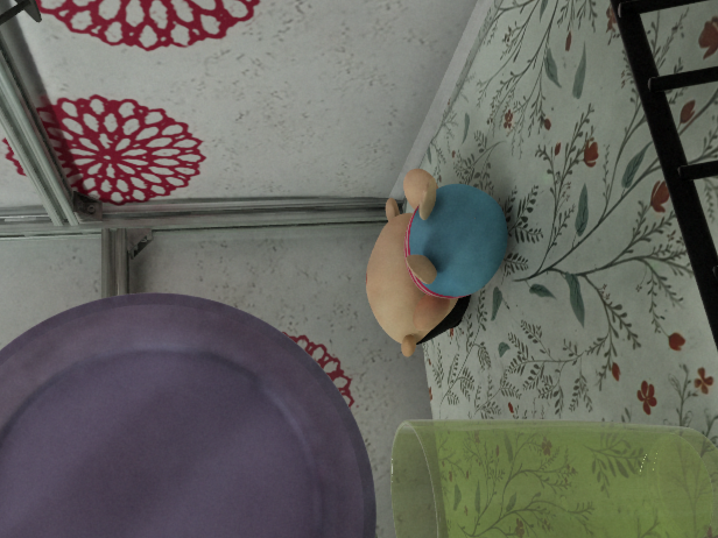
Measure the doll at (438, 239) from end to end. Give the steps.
True span ~ 14.5 cm
Endpoints: (379, 324), (476, 187)
Span in the image = sqrt((476 - 379)**2 + (324 - 187)**2) = 168 px
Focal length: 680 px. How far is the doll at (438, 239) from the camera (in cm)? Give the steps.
Depth = focal length * true span / span in the image = 680 * 14.5 / 168 = 58.7 cm
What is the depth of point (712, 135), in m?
0.31
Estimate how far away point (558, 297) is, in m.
0.46
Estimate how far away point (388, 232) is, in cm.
60.1
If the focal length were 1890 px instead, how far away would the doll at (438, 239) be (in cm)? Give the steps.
Depth = focal length * true span / span in the image = 1890 * 14.5 / 168 = 163.1 cm
